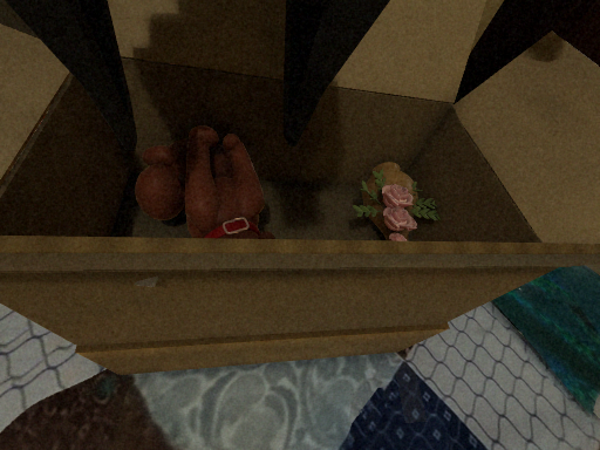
Q: Where along the depth axis is the brown dog figurine at x=192, y=185, counting from the camera in centimetres? No need to be exact.
A: It's 18 cm away.
Q: Distance from camera: which is greater, point x=95, y=143 or point x=599, y=314?
A: point x=599, y=314
Q: Say the depth of the brown cardboard box at x=247, y=350. Answer in centimetres. No need to be exact.
A: The brown cardboard box at x=247, y=350 sits about 22 cm away.
Q: Along the viewing direction, how far away is the pink flower vase at x=389, y=198 in centimetres? No need to be exact.
A: The camera is 23 cm from the pink flower vase at x=389, y=198.
Q: How distant is the brown cardboard box at x=247, y=350 from the pink flower vase at x=389, y=198 in centimetres? No need to be exact.
A: Looks like 16 cm.
Q: how far away is point x=270, y=220 from the brown dog figurine at x=192, y=185
Answer in centimetres. No need to be exact.
A: Straight line: 9 cm.
